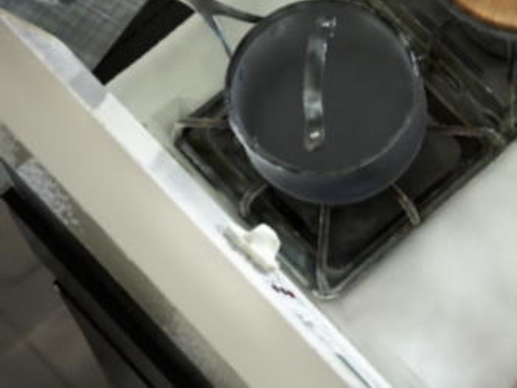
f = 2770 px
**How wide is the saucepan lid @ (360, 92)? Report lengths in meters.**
Around 0.17 m across.

